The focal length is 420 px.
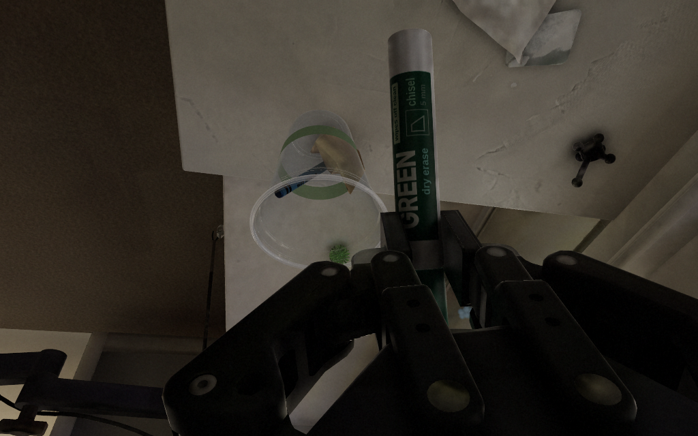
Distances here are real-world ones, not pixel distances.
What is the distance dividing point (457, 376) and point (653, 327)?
2.33 inches

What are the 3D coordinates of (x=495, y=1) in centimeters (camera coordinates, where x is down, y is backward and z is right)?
(-14.2, -27.8, 9.6)

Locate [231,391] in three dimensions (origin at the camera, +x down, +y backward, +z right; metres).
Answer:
(0.033, -0.080, -0.022)

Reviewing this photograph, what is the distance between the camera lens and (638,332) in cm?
10.4

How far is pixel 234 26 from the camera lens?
29.7 centimetres

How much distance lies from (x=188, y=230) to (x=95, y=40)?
2.976 ft

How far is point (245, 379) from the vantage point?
84 millimetres

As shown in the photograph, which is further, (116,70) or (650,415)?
(116,70)

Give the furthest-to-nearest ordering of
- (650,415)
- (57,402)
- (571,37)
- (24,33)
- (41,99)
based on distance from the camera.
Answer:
(41,99) → (24,33) → (57,402) → (571,37) → (650,415)

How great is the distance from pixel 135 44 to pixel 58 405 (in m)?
1.297

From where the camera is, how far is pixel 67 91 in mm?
1477

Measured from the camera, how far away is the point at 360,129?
14.31 inches

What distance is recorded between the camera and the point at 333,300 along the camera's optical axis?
4.60 inches

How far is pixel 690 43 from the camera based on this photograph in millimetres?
321

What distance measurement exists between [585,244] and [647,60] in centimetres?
24.0

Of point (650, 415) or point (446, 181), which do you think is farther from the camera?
point (446, 181)

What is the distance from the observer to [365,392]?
3.21 inches
